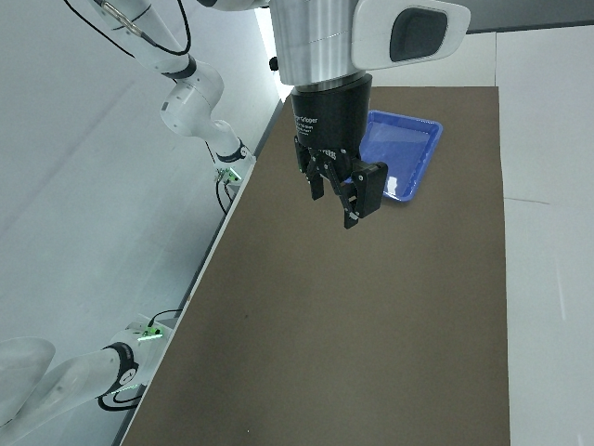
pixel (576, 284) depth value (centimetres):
39.6
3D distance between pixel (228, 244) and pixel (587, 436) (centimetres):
87.4
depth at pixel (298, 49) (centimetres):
12.0
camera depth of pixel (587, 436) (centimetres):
31.9
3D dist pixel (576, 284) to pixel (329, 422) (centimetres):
63.4
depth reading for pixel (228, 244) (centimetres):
61.2
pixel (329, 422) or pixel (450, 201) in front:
pixel (329, 422)
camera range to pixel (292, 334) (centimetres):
47.2
